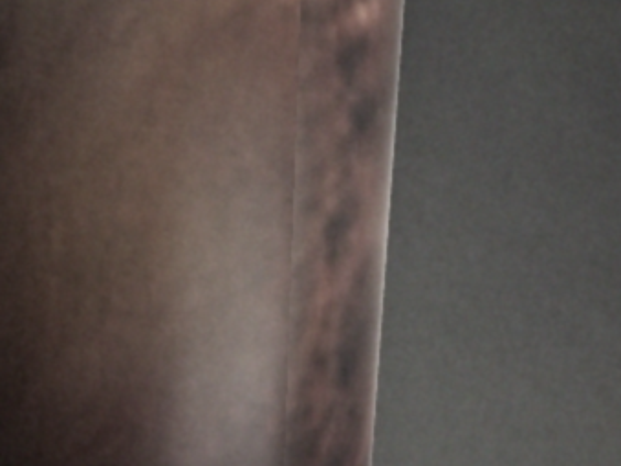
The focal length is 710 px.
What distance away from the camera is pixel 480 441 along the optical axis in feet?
0.597

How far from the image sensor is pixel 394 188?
0.175 meters

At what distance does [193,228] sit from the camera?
3.41 inches

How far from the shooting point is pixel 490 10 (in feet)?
0.586

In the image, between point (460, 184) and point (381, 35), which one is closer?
point (381, 35)

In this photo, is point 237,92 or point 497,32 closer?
point 237,92

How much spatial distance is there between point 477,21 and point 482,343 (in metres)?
0.075

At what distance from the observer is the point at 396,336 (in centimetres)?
17.6

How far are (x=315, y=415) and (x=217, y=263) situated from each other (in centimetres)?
2.7

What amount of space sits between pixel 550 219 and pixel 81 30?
133 millimetres

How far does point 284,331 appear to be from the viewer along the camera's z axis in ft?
0.309

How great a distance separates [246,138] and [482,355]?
0.369 feet

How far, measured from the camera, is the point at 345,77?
0.097 metres

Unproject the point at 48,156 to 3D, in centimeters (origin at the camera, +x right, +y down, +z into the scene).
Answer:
(-3.2, -1.0, 8.4)

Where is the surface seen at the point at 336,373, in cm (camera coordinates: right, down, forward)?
(0.3, 2.0, 10.2)

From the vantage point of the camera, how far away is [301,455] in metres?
0.099

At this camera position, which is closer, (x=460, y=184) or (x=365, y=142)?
(x=365, y=142)
